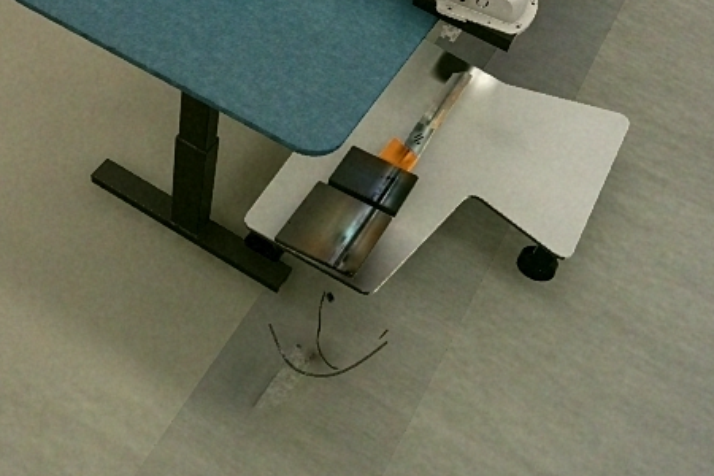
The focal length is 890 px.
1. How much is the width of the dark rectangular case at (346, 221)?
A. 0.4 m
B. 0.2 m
B
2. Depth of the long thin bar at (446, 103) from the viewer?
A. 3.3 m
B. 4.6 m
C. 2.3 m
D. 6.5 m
C
